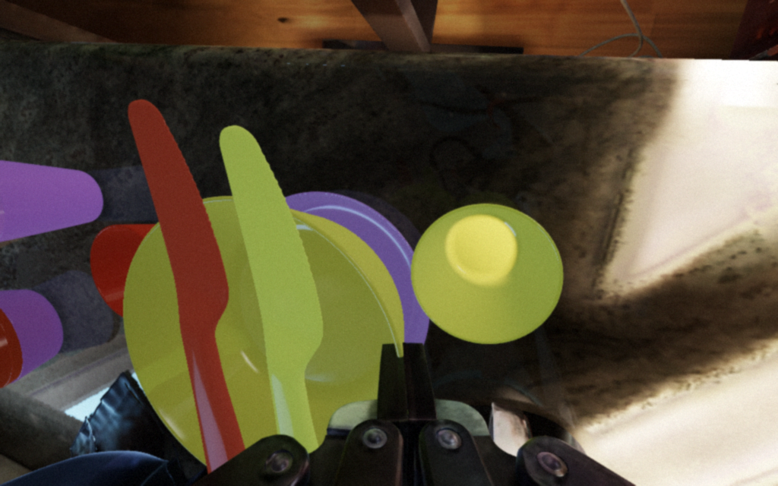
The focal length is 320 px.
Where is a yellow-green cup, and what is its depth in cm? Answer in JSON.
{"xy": [518, 283], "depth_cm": 21.6}
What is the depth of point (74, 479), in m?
0.362
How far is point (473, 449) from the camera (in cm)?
6.3
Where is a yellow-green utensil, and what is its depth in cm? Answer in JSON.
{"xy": [295, 321], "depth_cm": 10.5}
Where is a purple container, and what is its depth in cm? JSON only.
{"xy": [38, 326], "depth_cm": 39.1}
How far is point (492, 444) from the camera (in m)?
0.071
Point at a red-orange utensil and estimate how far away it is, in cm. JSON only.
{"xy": [217, 436], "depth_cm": 12.0}
